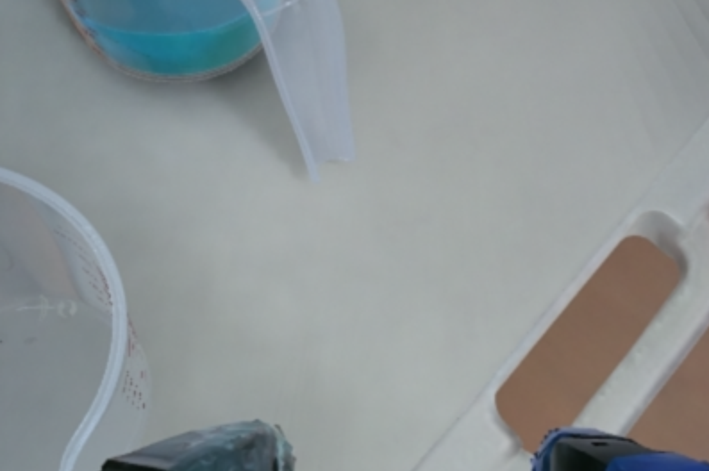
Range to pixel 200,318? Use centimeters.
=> 29.2 cm
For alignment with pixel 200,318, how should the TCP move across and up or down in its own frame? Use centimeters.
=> 8.0 cm to the left and 4.7 cm down
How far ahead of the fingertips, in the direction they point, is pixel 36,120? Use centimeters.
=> 20.4 cm
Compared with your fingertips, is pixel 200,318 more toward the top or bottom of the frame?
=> top
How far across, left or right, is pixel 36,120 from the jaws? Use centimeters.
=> 14.4 cm to the left
